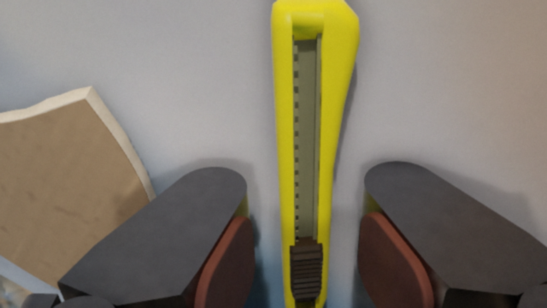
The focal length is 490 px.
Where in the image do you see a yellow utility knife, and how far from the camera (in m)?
[302,86], 0.126 m

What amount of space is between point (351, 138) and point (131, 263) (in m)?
0.070

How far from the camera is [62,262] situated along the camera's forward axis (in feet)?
0.592

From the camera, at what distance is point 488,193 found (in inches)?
5.94

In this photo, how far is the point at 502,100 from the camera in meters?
0.132

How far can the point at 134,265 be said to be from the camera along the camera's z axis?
114mm

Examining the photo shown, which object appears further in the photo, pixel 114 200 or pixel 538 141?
pixel 114 200

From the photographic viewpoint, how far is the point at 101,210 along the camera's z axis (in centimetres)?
16.3

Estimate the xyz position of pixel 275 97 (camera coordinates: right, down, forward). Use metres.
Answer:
(0.001, -0.014, 0.126)

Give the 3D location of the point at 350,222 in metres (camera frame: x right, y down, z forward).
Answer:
(0.026, 0.023, 0.163)

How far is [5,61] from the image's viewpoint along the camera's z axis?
0.140 m

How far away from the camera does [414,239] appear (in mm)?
118

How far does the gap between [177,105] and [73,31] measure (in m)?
0.034

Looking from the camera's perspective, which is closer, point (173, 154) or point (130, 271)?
point (130, 271)

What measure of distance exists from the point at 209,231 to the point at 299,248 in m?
0.041

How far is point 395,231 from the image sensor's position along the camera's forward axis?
12.3 cm

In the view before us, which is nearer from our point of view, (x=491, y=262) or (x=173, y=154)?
(x=491, y=262)

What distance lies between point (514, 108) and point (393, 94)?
0.033 meters
